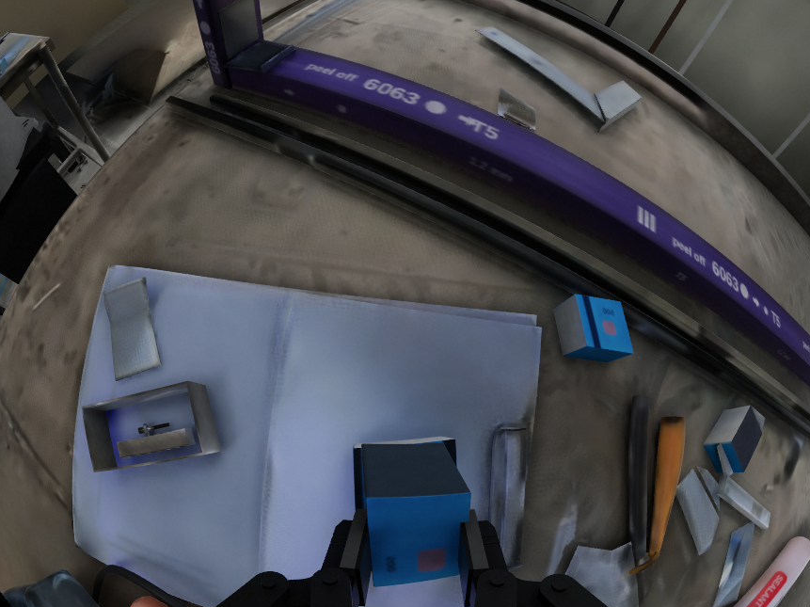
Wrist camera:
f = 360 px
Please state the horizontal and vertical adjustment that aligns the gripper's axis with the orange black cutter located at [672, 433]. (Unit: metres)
0.197 m to the right, then 0.019 m down

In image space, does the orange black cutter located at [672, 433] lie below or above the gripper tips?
above

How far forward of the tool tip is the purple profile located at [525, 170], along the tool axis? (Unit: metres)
approximately 0.148 m

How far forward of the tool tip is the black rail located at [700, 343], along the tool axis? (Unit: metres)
approximately 0.147 m

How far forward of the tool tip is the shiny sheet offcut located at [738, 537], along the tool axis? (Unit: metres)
approximately 0.072 m

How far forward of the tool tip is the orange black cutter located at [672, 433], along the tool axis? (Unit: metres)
approximately 0.095 m

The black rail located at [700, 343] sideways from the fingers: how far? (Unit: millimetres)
267 mm to the right

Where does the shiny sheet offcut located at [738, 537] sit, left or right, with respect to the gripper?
right

